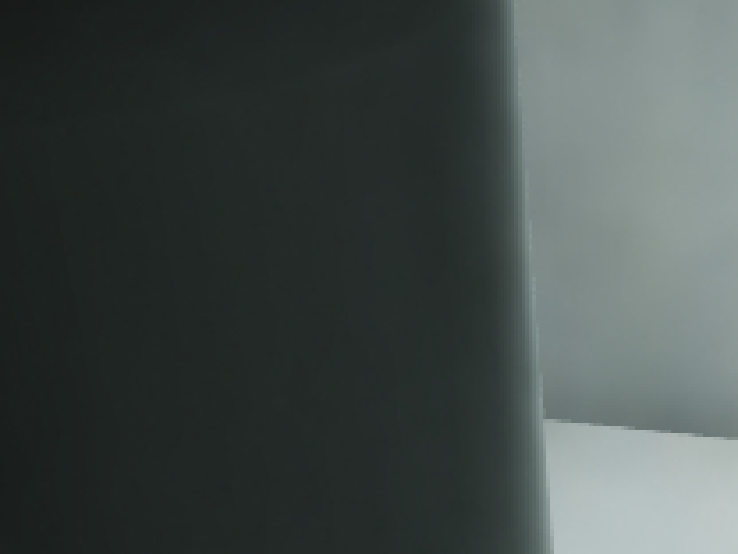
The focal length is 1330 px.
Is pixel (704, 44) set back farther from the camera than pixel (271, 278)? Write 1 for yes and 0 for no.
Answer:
1
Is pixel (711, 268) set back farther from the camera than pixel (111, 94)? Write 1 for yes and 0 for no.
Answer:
1
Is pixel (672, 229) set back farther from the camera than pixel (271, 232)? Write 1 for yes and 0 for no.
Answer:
1
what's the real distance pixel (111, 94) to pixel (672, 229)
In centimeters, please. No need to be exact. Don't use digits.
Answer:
Fifty-five centimetres
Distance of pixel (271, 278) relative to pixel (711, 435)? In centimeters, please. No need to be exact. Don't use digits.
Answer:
Sixty centimetres
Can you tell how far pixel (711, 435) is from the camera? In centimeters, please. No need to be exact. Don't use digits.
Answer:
Seventy-nine centimetres
